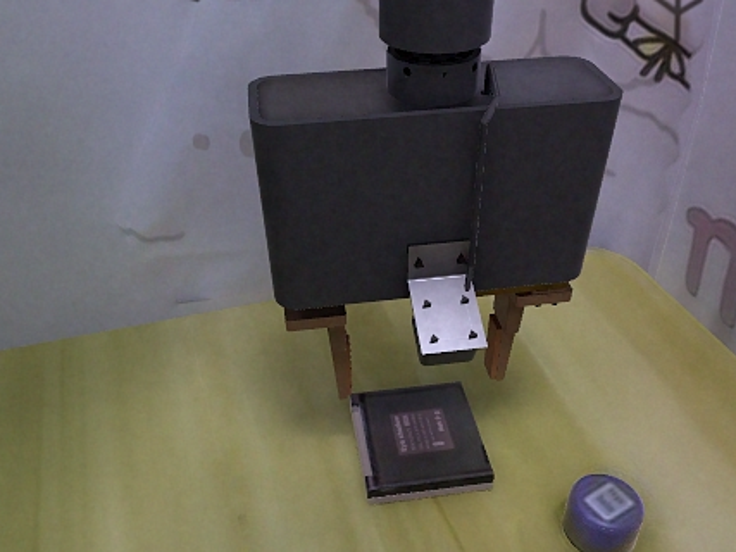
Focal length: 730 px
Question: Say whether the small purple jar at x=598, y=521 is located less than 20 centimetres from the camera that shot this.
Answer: No

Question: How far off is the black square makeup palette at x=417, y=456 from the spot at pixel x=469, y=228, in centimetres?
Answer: 13.6 centimetres

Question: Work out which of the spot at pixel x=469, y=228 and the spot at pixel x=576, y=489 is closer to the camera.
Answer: The spot at pixel x=469, y=228

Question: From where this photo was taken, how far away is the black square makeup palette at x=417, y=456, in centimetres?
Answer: 37.6 centimetres

